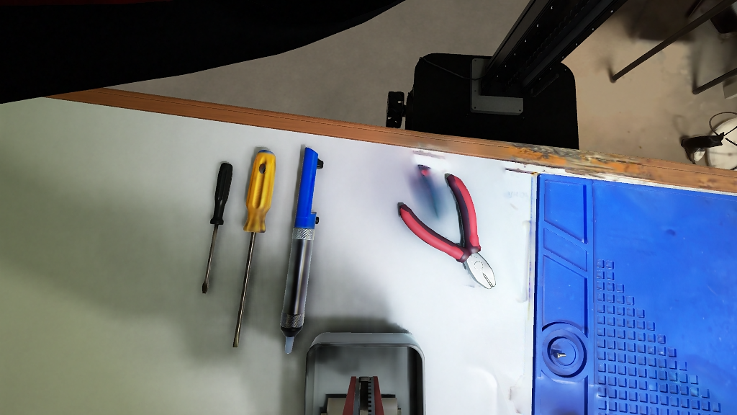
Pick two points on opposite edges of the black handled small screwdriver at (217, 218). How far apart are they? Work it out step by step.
True span: about 12.1 cm
Edges: (205, 293), (227, 162)
Span in pixels = sqrt((227 - 205)^2 + (293 - 162)^2) = 133 px
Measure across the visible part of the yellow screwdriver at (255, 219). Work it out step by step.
True span: about 17.4 cm
Edges: (237, 347), (266, 149)
Span in pixels = sqrt((266 - 237)^2 + (347 - 149)^2) = 200 px
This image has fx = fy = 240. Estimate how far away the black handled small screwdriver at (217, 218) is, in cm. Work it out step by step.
Distance from the camera = focal length * true span / span in pixels = 240 * 12.1 / 133 = 21.8 cm
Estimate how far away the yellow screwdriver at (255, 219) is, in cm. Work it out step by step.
Distance from the camera = focal length * true span / span in pixels = 240 * 17.4 / 200 = 20.9 cm
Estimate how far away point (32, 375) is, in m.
0.21
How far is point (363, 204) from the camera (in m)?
0.23
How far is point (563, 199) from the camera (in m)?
0.23
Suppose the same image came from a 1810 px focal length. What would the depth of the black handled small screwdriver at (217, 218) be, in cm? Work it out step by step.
Distance from the camera = focal length * true span / span in pixels = 1810 * 12.1 / 133 = 164.7 cm
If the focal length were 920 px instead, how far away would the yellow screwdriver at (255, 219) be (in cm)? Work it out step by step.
Distance from the camera = focal length * true span / span in pixels = 920 * 17.4 / 200 = 80.0 cm
